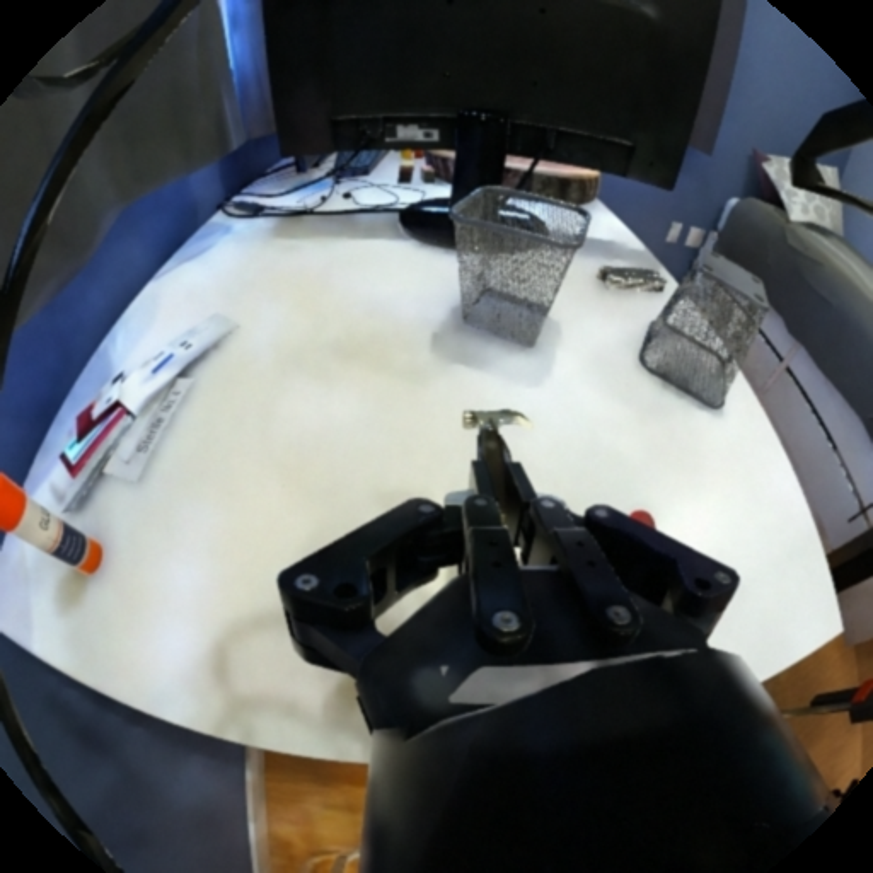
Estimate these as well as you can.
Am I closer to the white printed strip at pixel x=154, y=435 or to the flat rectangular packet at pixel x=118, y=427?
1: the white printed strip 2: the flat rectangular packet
1: the white printed strip

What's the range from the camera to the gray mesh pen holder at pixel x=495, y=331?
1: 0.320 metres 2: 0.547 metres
1: 0.320 metres

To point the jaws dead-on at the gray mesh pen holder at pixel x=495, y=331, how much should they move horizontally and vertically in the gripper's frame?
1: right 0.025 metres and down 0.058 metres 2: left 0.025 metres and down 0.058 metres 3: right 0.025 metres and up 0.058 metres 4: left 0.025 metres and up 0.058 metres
3: right 0.025 metres and up 0.058 metres

